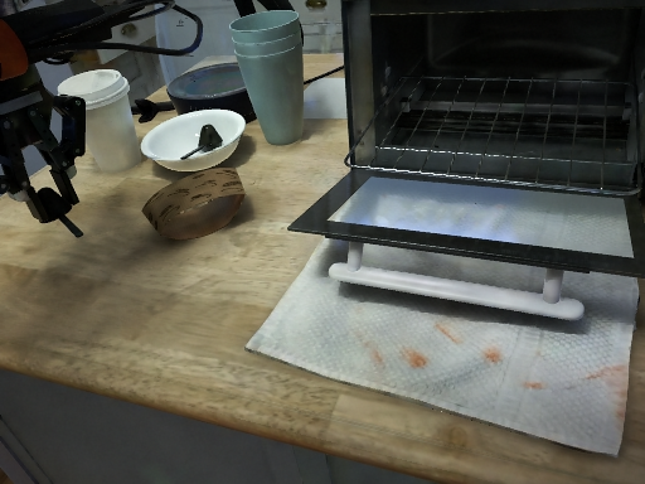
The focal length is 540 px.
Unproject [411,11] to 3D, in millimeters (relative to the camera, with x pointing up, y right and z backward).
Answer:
(219, 85, -514)

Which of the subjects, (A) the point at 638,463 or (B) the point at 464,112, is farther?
(B) the point at 464,112

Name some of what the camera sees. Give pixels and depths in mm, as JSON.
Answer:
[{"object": "brown patterned sleeve", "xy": [170, 223], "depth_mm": 601}, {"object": "white disposable cup lid", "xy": [91, 87], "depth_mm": 682}, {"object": "stacked pale teal cups", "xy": [247, 33], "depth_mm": 644}]

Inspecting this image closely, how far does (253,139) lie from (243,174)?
10.3cm

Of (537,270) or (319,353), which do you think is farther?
(537,270)

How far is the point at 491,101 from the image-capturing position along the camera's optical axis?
2.324ft

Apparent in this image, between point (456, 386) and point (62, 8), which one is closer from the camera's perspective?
point (456, 386)

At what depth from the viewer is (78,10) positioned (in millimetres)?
430

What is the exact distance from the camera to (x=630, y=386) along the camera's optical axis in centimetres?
36.8

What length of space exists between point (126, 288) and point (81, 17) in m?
0.246

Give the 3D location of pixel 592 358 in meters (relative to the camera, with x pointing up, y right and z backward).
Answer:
(-0.082, 0.191, -0.382)

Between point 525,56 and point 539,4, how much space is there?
241 millimetres

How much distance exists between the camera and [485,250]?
16.13 inches

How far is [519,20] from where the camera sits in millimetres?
687

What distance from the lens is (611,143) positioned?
582 millimetres

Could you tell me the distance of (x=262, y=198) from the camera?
636 mm

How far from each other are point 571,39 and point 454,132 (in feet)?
0.639

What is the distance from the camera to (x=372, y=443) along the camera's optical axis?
36.2 centimetres
